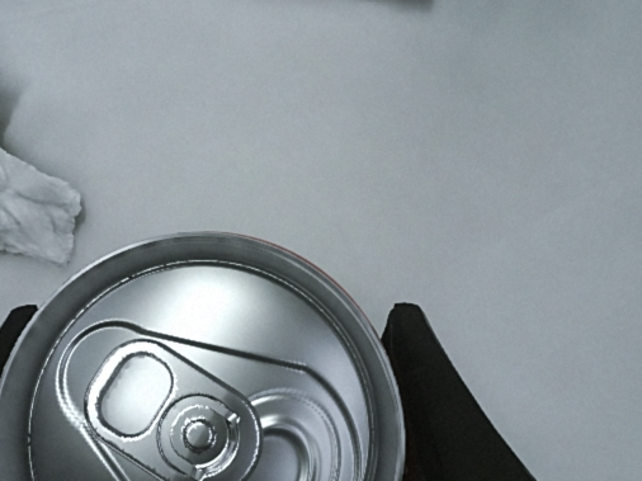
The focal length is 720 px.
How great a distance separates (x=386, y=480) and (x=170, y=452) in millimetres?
28

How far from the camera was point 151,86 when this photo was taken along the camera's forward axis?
0.271 meters

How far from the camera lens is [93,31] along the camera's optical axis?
0.271m

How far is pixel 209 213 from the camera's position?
27.0cm

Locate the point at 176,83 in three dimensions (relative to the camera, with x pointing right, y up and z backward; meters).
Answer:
(-0.056, 0.061, -0.272)

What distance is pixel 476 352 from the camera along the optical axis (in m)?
0.275

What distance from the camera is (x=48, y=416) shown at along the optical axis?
9.4 cm

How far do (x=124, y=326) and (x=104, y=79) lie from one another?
0.647 ft

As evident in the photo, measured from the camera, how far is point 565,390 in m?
0.277

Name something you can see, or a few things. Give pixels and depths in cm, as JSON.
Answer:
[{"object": "drink can", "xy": [175, 377], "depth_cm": 9.4}]

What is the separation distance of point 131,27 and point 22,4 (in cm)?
4.4

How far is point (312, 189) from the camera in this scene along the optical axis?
0.274 meters

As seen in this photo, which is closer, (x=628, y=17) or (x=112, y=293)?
(x=112, y=293)

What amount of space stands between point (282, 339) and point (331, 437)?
1.5cm

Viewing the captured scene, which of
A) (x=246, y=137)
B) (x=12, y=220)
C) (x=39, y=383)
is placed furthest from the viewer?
(x=246, y=137)

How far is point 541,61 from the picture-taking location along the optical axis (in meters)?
0.285

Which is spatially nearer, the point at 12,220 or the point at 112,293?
the point at 112,293

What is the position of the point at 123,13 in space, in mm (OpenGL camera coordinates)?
(-77, 89, -272)
